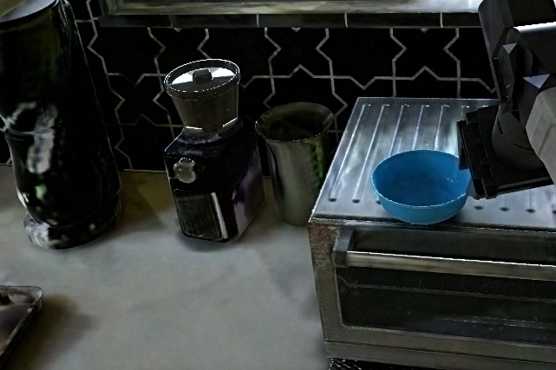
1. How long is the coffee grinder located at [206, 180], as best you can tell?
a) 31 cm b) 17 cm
a
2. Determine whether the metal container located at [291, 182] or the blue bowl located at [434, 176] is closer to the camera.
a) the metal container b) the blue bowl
b
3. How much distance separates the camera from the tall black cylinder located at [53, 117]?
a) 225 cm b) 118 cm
b
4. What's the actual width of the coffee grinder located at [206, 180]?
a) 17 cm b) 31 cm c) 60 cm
a
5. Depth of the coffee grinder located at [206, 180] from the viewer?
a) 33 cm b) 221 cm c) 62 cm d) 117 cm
d
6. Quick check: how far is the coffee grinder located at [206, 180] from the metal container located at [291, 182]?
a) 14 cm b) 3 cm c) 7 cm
a
